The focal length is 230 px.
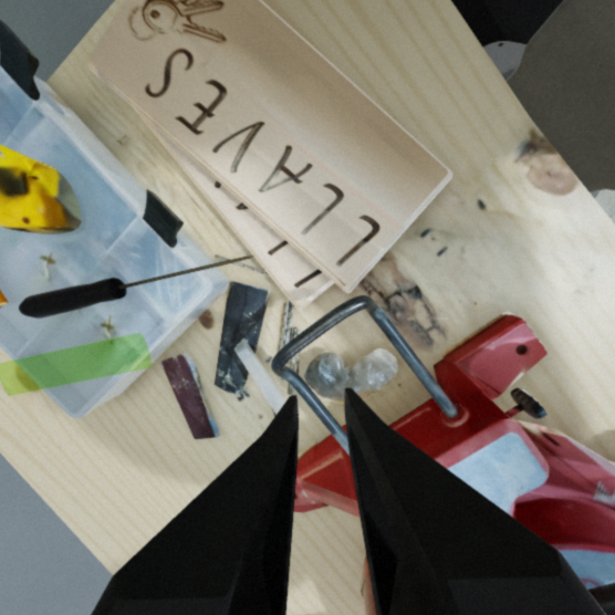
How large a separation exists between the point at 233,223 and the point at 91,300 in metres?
0.134

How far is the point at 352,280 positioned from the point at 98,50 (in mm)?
279

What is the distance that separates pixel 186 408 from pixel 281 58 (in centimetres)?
34.2

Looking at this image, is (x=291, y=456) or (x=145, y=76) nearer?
(x=291, y=456)

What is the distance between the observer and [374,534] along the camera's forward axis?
71mm

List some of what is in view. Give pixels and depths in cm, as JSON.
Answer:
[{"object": "wooden sign", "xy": [278, 118], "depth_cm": 18.6}, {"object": "green plastic ruler", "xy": [86, 363], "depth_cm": 22.4}, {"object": "translucent white strip", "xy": [247, 358], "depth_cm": 24.1}]

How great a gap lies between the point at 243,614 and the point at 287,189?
212 millimetres

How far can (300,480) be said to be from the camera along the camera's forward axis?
0.771 ft

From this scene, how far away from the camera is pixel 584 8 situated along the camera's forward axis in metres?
0.178

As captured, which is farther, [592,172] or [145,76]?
[592,172]

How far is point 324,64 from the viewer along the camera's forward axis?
0.588 ft

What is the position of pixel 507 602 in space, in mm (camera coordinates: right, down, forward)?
(24, 36, 28)

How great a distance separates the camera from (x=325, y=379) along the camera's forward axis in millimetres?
226

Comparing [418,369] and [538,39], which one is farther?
[538,39]

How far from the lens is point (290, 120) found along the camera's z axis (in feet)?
0.609

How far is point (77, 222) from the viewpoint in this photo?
204 millimetres

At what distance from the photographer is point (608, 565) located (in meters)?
0.152

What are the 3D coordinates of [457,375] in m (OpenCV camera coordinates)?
(0.136, 0.061, 0.205)
